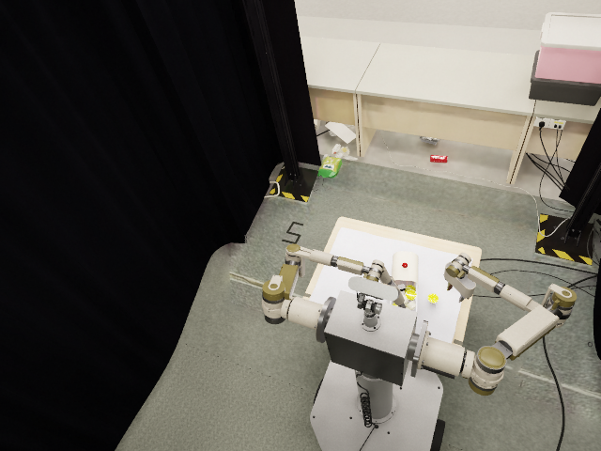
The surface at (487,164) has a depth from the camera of 3.5 meters.
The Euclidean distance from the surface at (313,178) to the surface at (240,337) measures 1.4 meters.
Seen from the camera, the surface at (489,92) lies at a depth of 2.9 meters.
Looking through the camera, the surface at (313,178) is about 3.6 meters away.
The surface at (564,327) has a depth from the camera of 2.6 meters.
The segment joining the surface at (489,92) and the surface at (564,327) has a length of 1.6 meters.
